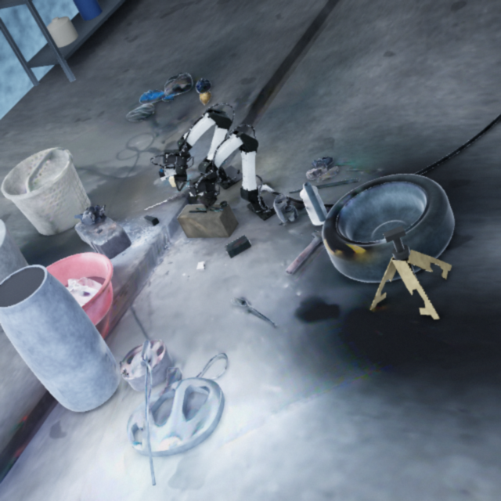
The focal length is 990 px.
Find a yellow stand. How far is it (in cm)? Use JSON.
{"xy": [409, 279], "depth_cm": 386.9}
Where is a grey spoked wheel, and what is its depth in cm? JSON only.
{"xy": [180, 435], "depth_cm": 385.7}
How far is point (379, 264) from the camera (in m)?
4.060
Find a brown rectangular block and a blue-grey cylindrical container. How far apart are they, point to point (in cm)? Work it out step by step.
Brown rectangular block: pixel (206, 226), depth ≈ 488.5 cm
Blue-grey cylindrical container: pixel (74, 369), depth ≈ 408.7 cm
Difference in the image plane ≈ 79.5 cm
Depth difference = 488.5 - 408.7 = 79.8 cm
Straight-line distance = sqrt(difference in the image plane^2 + depth difference^2) = sqrt(79.5^2 + 79.8^2) = 112.6 cm
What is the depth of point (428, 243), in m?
4.045
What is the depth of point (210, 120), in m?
5.078
